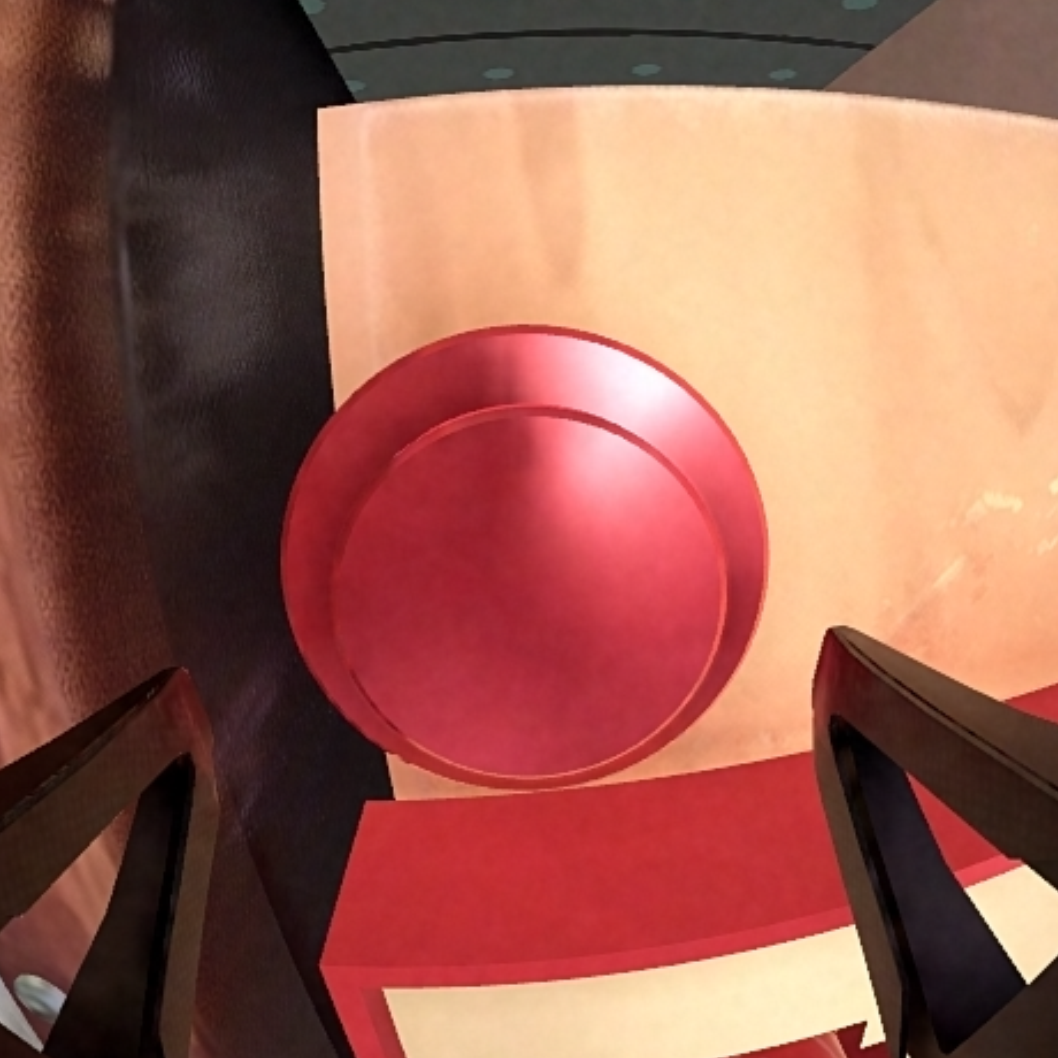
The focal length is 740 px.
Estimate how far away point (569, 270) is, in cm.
14.8
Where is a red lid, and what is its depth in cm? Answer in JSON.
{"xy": [433, 608], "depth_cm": 11.8}
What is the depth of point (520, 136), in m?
0.145
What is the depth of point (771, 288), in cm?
15.1
